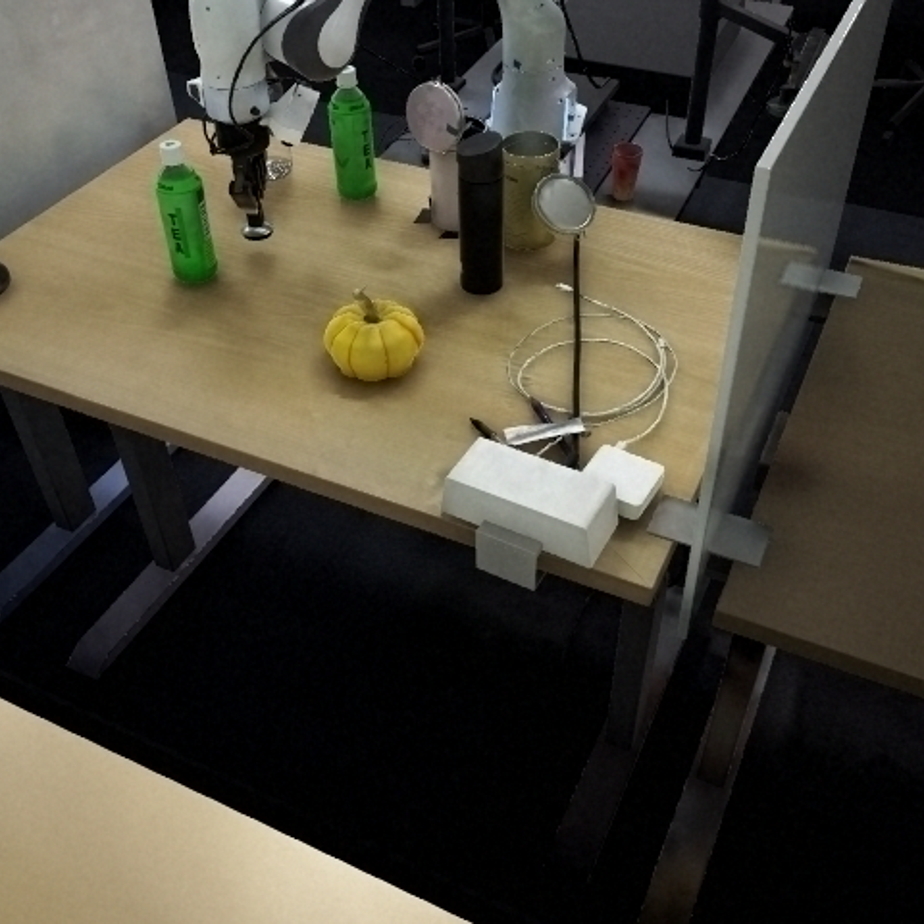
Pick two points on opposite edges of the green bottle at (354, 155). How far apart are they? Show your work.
True span ≈ 17.9 cm
Edge pixels: (347, 88), (359, 200)
Span in pixels = √((359 − 347)² + (200 − 88)²) = 113 px
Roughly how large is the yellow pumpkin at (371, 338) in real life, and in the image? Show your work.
True span ≈ 12.1 cm
Edge pixels: (333, 317), (411, 361)
Span in pixels = √((411 − 333)² + (361 − 317)²) = 90 px
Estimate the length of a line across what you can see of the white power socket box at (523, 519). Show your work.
True span ≈ 18.8 cm
Edge pixels: (443, 491), (604, 547)
Span in pixels = √((604 − 443)² + (547 − 491)²) = 170 px
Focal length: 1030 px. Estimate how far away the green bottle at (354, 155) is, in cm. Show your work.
Distance = focal length × true span ÷ span in pixels = 1030 × 17.9 ÷ 113 = 163.2 cm
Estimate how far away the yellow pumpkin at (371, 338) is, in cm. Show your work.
Distance = focal length × true span ÷ span in pixels = 1030 × 12.1 ÷ 90 = 138.5 cm
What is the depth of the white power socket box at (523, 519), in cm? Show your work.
Distance = focal length × true span ÷ span in pixels = 1030 × 18.8 ÷ 170 = 113.9 cm
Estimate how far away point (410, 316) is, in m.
1.361
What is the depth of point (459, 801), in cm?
180.7
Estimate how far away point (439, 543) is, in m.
2.258
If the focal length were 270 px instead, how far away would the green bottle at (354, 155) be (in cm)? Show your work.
Distance = focal length × true span ÷ span in pixels = 270 × 17.9 ÷ 113 = 42.8 cm
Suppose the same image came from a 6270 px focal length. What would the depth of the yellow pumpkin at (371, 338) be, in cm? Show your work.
Distance = focal length × true span ÷ span in pixels = 6270 × 12.1 ÷ 90 = 843.0 cm
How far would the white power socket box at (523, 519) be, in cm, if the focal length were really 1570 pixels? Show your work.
Distance = focal length × true span ÷ span in pixels = 1570 × 18.8 ÷ 170 = 173.6 cm
